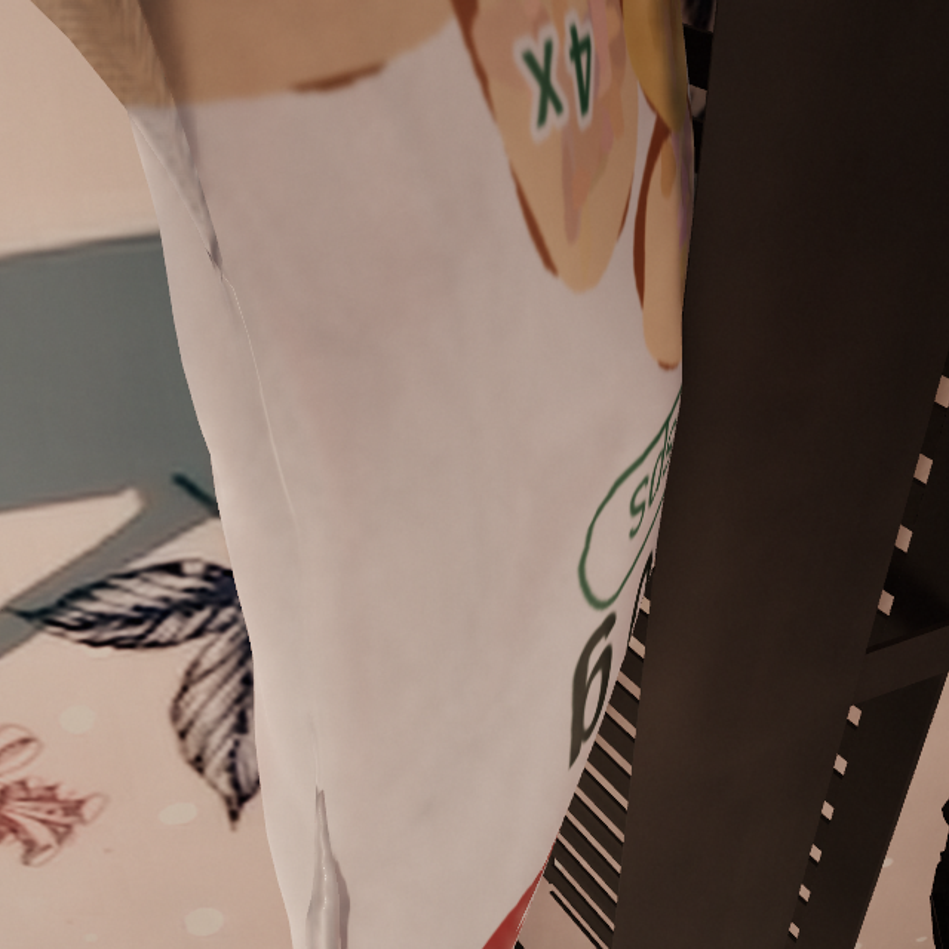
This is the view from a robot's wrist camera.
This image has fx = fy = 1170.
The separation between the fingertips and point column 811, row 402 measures 4 inches.
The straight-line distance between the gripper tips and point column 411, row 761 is 1 inch.
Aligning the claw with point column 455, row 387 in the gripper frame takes 1 inch to the right and 1 inch up.
